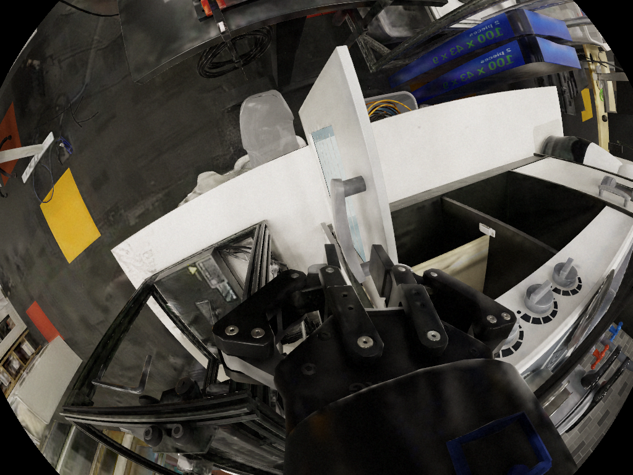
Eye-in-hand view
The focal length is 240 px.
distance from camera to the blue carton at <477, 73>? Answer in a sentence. It's roughly 64.6 cm from the lens.
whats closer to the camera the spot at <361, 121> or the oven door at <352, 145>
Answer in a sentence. The nearer one is the spot at <361, 121>.
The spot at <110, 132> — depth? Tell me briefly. About 107.7 cm from the camera.
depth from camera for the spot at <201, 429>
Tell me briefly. Estimated at 15.5 cm.
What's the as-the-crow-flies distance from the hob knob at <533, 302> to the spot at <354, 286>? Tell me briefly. Around 24.9 cm.
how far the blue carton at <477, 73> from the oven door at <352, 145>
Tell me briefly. Around 95.9 cm.
